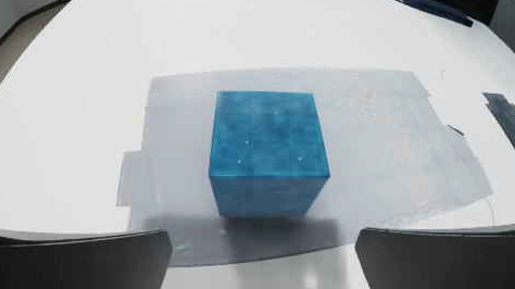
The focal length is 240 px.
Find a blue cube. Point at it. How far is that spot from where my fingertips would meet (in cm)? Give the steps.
Where the fingertips would meet: pixel (265, 242), depth ≈ 8.7 cm
Blue cube: pixel (260, 162), depth ≈ 11.5 cm
Ahead = object depth - fingertip depth = 11.5 - 8.7 = 2.8 cm
Right of the fingertips ≈ -0.1 cm
Down from the fingertips ≈ -2.9 cm
Straight-line distance = √(ahead² + right² + down²) = √(2.8² + (-0.1)² + (-2.9)²) = 4.0 cm
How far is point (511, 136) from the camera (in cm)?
22.1
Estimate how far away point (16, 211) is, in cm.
14.2
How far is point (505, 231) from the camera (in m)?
0.025
